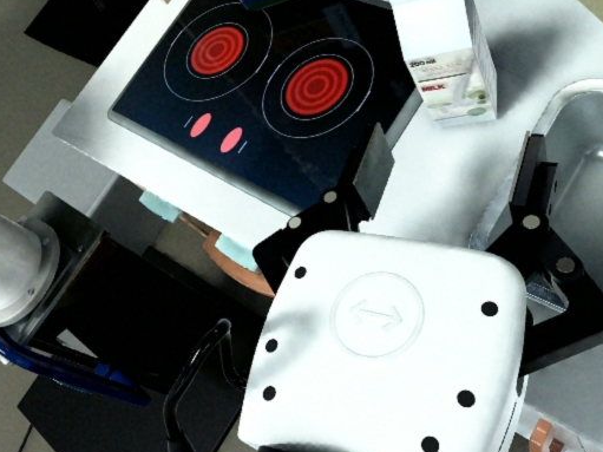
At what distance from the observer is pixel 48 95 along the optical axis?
152.8 centimetres

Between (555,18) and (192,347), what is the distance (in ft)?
2.428

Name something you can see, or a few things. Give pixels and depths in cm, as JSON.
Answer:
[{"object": "milk carton", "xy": [441, 48], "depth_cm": 34.4}]

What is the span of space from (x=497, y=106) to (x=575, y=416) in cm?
19.0

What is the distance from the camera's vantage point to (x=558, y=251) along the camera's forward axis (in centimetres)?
25.4

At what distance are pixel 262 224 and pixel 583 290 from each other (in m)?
0.239

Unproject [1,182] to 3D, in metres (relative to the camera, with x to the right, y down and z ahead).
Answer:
(-0.713, -0.104, 1.453)

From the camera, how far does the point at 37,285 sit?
0.647m

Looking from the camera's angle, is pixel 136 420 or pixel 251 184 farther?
pixel 136 420

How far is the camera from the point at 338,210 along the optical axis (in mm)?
297

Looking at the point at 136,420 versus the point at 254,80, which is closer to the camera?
the point at 254,80

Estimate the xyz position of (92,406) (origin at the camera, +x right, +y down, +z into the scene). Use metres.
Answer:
(-0.349, 0.302, 1.041)

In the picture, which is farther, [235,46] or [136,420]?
[136,420]

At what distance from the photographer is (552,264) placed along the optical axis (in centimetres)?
25.2

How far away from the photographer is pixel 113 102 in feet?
1.891

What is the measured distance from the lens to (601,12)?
0.059 feet

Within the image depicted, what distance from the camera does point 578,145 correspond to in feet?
1.347

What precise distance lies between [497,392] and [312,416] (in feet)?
0.220
